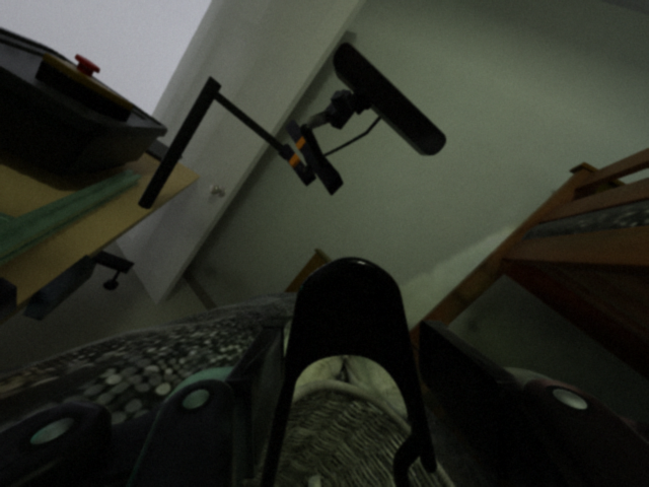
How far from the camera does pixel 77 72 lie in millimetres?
473

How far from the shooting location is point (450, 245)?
1.041 metres

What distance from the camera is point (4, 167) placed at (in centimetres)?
47.2

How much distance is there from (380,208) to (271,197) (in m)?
0.705

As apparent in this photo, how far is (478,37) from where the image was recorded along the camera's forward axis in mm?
1037

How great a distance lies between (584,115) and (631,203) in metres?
0.725

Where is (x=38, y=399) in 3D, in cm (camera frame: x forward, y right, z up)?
(29.7, -39.1, -21.2)

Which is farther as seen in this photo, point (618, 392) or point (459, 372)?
point (618, 392)

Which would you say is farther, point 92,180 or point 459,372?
point 92,180

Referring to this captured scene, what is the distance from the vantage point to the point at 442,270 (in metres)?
1.048

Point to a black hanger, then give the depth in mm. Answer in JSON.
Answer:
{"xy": [338, 317], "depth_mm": 92}

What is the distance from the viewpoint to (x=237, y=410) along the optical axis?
0.043 meters

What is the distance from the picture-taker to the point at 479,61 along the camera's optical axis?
1031 mm

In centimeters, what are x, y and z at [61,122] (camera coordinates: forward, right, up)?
(44.0, -53.2, 24.5)

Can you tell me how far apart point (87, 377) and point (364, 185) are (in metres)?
1.174

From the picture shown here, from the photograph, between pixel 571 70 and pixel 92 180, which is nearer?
pixel 92 180

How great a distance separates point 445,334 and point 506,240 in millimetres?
1018

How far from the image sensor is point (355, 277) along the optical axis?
88 mm
